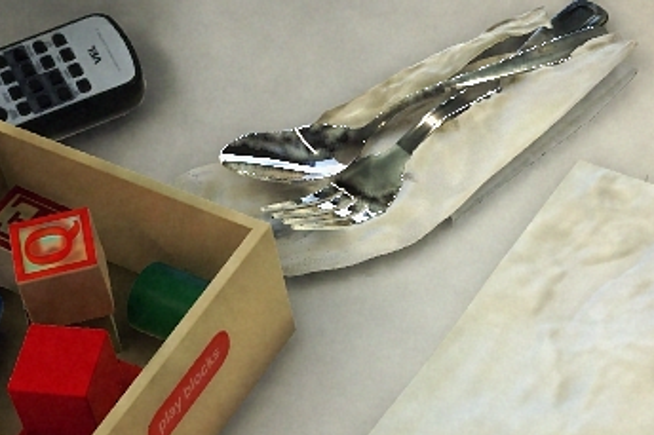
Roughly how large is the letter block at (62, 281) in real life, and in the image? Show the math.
True size ≈ 4.1 cm
Edge pixels: (48, 214), (72, 322)
Size in the image = √((72 - 48)² + (322 - 214)²) = 111 px
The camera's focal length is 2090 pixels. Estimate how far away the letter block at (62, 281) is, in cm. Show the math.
Distance from the camera = focal length · true size / size in the image = 2090 · 4.1 / 111 = 77.2 cm
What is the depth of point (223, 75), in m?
0.91
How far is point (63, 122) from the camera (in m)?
0.87
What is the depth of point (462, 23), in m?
0.92
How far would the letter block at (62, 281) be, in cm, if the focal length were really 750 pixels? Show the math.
Distance from the camera = focal length · true size / size in the image = 750 · 4.1 / 111 = 27.7 cm
